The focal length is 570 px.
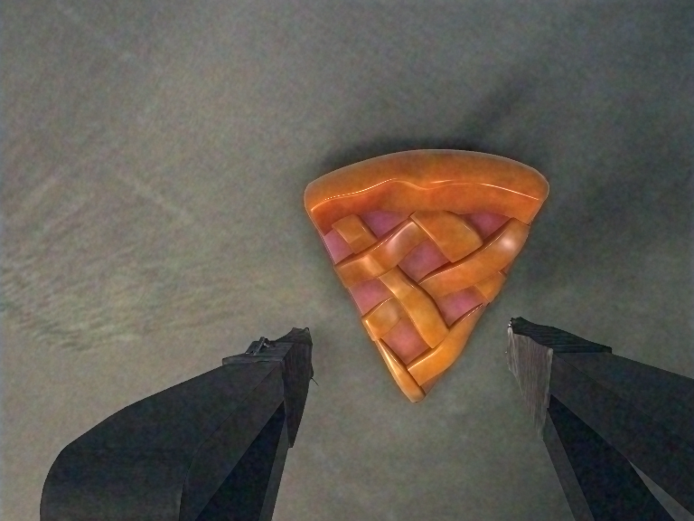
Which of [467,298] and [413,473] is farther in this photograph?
[413,473]

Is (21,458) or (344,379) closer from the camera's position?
(344,379)

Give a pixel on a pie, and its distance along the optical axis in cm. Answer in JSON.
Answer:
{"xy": [442, 204], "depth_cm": 13.1}

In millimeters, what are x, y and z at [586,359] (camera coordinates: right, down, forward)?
(48, 20, 114)

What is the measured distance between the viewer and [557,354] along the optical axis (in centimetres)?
11.9

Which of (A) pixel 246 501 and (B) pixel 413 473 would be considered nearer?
(A) pixel 246 501

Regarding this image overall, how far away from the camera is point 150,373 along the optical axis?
17.9 centimetres

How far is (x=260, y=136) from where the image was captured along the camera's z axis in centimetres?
14.4

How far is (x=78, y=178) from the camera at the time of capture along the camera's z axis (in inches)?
5.94

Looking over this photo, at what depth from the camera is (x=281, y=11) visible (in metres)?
0.13

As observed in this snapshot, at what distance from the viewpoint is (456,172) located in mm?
126

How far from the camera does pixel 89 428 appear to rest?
191 millimetres

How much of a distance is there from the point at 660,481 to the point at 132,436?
0.08 metres

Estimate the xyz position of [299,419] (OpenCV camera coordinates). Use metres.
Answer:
(-0.012, 0.039, 0.139)

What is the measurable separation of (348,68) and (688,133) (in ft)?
0.28

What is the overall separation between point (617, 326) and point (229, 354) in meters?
0.11

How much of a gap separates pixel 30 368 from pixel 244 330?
0.234 feet

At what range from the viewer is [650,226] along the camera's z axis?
0.492 feet
